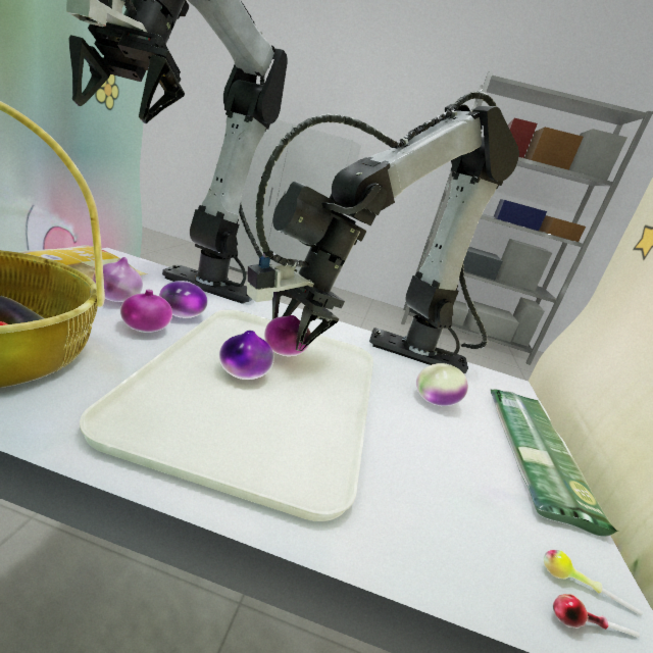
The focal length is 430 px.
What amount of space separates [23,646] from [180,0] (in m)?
1.214

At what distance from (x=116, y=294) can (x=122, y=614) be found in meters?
0.770

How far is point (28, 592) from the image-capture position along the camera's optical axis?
3.184 ft

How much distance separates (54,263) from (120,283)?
0.109 meters

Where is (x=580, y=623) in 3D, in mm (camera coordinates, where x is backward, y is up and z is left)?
(-366, -254, -217)

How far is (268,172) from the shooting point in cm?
51.5

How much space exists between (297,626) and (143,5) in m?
1.266

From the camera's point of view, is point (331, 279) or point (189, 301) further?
point (189, 301)

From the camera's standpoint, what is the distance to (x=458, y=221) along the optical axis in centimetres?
73.5

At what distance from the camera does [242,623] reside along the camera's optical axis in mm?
1025

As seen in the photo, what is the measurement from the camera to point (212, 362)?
0.632 meters

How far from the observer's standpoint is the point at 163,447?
448 millimetres

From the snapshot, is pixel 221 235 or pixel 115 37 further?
pixel 221 235

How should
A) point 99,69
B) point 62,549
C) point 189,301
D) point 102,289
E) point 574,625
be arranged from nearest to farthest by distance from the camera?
point 574,625 < point 102,289 < point 99,69 < point 189,301 < point 62,549

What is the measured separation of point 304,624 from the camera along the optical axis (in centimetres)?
106.0

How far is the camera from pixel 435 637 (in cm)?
36.2

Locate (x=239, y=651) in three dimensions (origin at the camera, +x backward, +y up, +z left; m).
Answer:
(-0.969, -0.737, 0.198)
